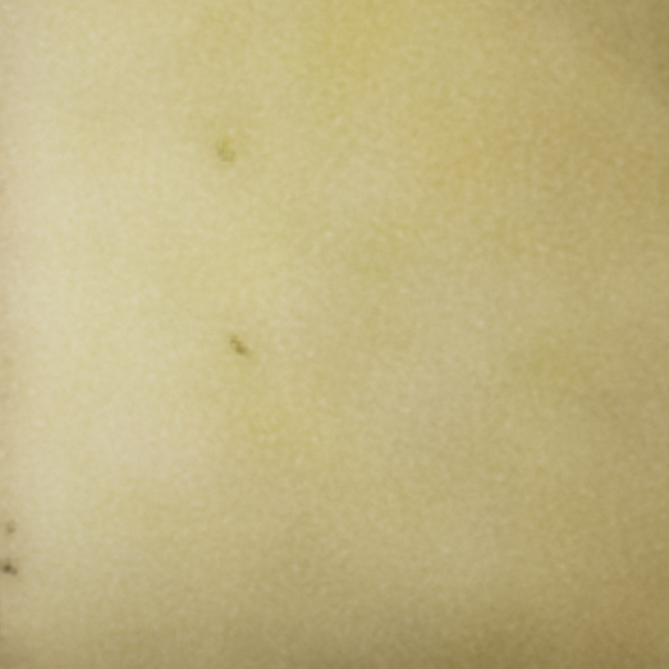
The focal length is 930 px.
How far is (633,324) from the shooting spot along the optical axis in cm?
7.7

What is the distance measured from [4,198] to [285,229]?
0.023 metres

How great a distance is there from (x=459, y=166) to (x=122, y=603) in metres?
0.047

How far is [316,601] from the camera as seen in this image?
3.14 inches

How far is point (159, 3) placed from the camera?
76mm

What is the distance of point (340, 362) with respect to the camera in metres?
0.078

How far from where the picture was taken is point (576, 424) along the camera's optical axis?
0.078 meters

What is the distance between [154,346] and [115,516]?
0.049ft

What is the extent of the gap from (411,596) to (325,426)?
1.6 centimetres

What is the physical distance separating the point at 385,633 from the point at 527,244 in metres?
0.035

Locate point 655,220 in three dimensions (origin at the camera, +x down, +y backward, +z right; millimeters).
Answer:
(-9, -77, 27)

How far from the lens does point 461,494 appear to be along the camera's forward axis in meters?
0.079

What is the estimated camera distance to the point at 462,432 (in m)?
0.078

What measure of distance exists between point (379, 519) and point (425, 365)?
0.014 m

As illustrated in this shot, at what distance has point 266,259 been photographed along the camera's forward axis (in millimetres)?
77

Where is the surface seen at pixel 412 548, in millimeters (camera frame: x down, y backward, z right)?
(18, -79, 7)

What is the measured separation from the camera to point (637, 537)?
0.079 meters

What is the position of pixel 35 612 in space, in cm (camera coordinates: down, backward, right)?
(2.4, -8.0, -2.5)
